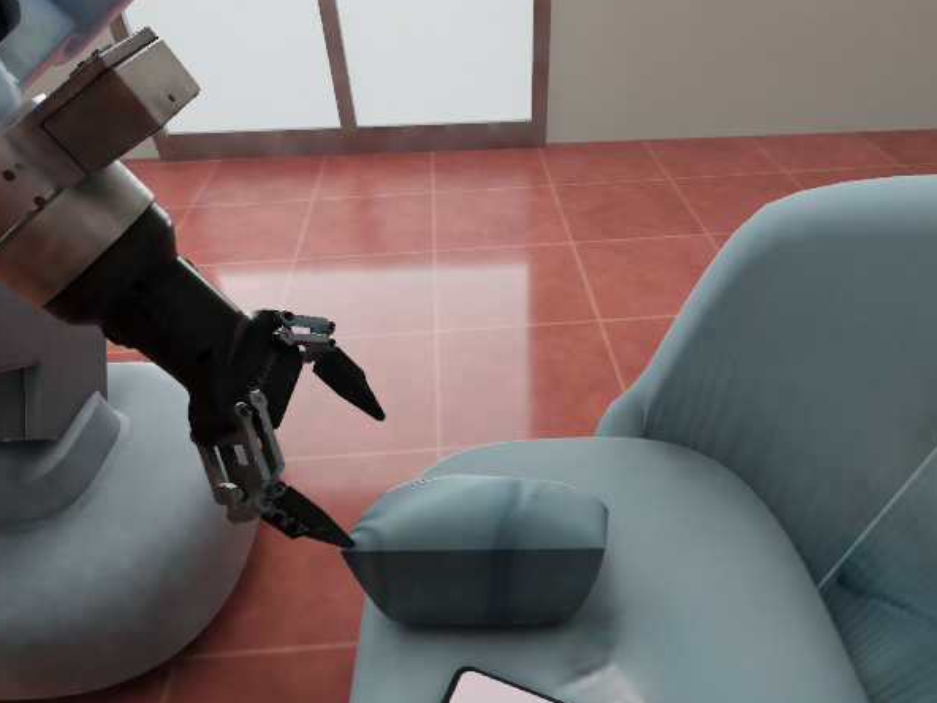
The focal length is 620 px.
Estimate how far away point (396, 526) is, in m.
0.383
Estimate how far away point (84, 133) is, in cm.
22.9
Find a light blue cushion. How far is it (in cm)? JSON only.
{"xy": [491, 558], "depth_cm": 38.3}
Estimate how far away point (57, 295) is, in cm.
26.3
